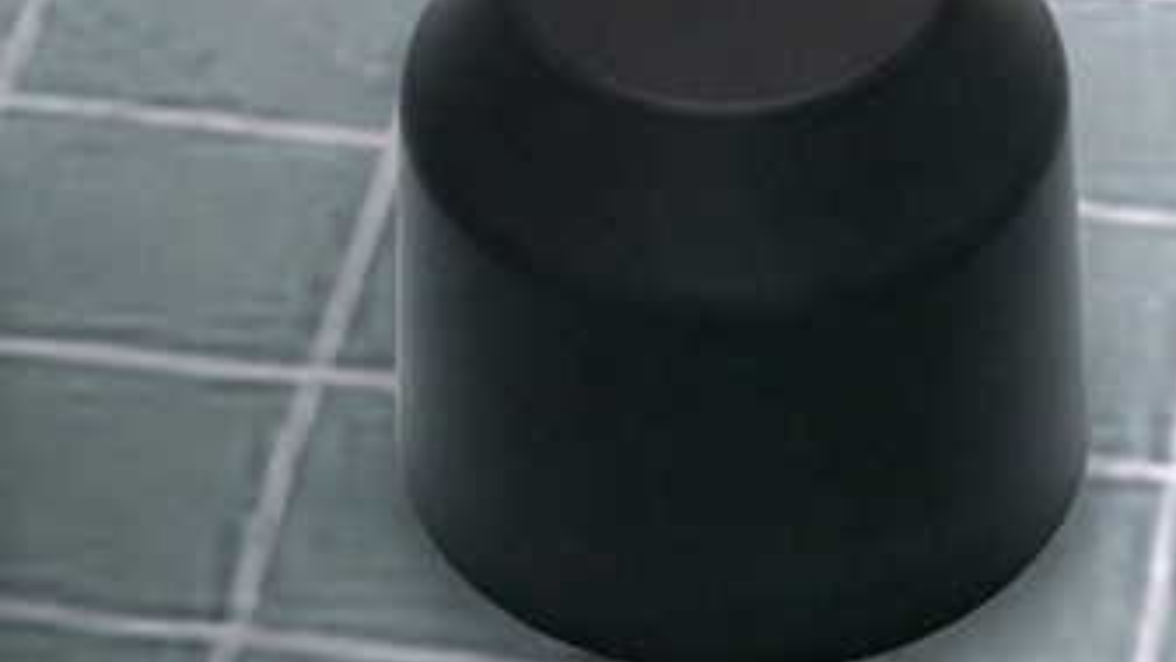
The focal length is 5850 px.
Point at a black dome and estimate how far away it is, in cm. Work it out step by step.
Position in the image: (743, 369)
Endpoints: (399, 243), (1081, 243)
Apparent size = 1081 - 399 = 682 px
Physical size ≈ 7.1 cm
Distance = focal length * physical size / apparent size = 5850 * 7.1 / 682 = 60.9 cm
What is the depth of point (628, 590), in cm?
60.7
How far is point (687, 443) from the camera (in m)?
0.592
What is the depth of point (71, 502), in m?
0.632
